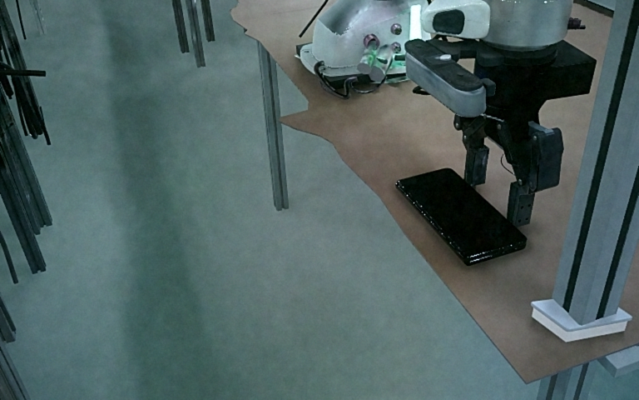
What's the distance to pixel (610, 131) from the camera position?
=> 44.2 cm
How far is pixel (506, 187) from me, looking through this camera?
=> 73.6 cm
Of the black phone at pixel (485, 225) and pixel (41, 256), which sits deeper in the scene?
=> pixel (41, 256)
